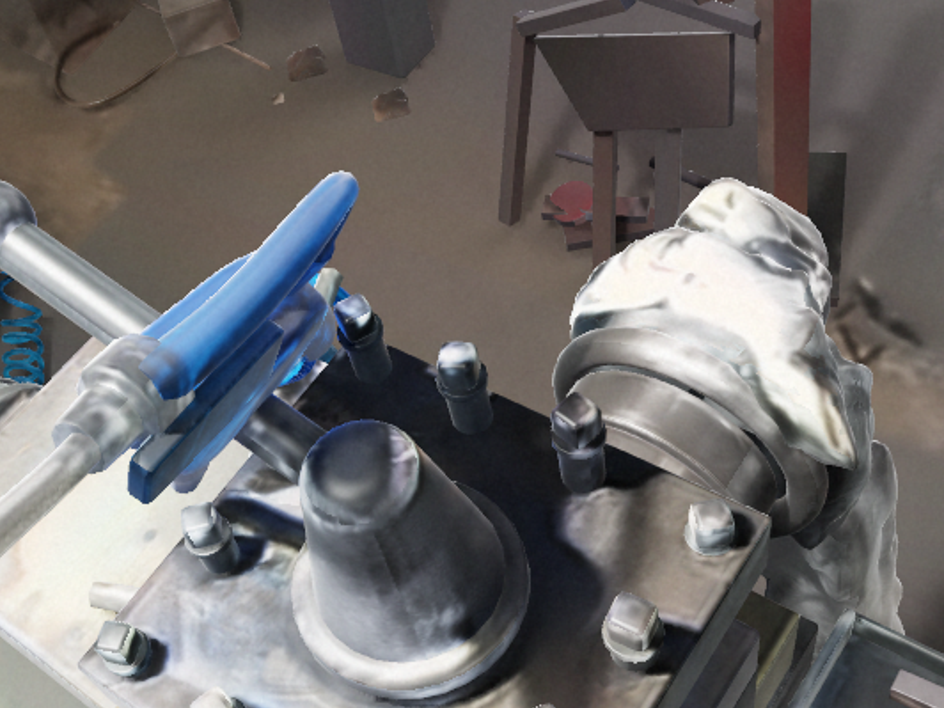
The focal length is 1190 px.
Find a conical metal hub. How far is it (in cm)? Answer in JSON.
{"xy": [396, 598], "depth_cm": 28.0}
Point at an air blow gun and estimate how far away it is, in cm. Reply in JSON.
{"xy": [190, 361], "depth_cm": 21.5}
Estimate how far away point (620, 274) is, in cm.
59.1
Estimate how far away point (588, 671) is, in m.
0.298
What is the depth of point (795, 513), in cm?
56.9
